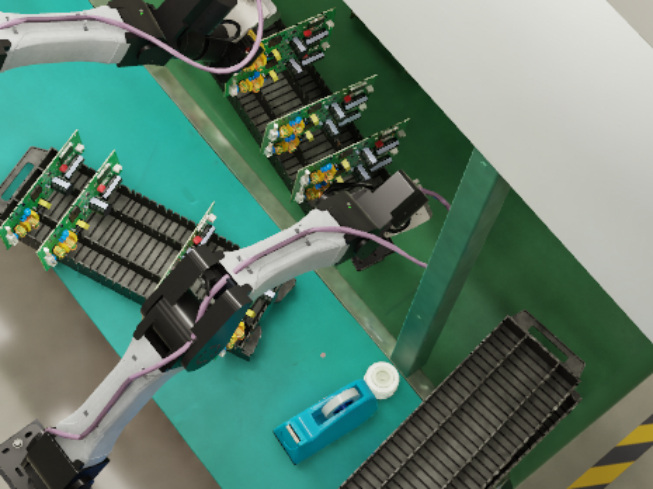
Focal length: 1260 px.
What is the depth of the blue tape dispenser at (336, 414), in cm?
173.5
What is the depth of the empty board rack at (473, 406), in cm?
172.0
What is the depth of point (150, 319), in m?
1.464
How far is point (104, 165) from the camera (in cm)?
181.3
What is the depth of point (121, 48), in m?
1.623
